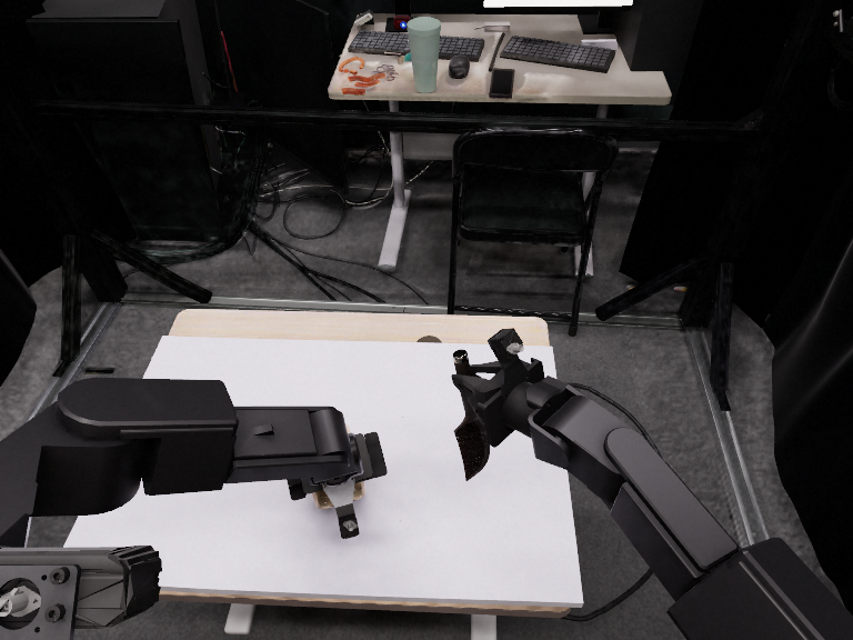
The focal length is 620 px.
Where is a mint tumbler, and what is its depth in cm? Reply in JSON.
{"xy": [427, 61], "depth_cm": 169.1}
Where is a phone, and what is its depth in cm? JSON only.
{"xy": [503, 83], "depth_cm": 177.6}
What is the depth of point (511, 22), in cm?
210.5
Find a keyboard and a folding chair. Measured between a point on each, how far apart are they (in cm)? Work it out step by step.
Keyboard: pixel (517, 48), depth ≈ 191.7 cm
Folding chair: pixel (543, 199), depth ≈ 192.7 cm
Gap in the image plane ≈ 47.6 cm
Depth gap = 192.7 - 191.7 = 1.0 cm
Straight-line distance = √(gap in the image plane² + depth gap²) = √(47.6² + 1.0²) = 47.6 cm
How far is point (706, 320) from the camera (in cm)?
206.0
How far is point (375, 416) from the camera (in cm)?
112.3
